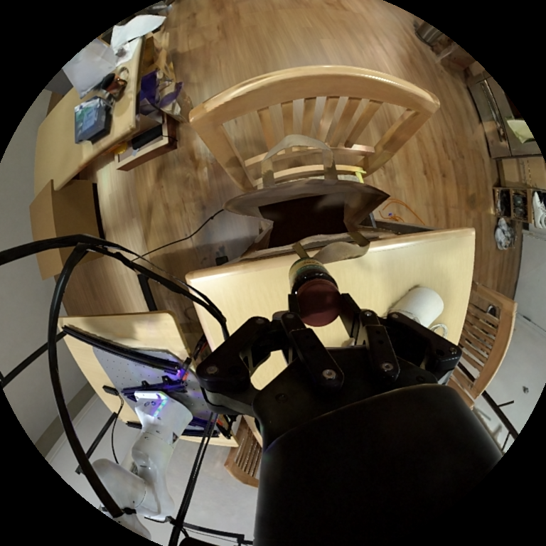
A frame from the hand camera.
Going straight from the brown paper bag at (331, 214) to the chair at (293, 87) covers 46.4 cm.
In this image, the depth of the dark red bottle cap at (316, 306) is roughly 16.1 cm.
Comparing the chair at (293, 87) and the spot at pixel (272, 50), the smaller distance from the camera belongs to the chair at (293, 87).
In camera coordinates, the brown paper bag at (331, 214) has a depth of 65.2 cm.
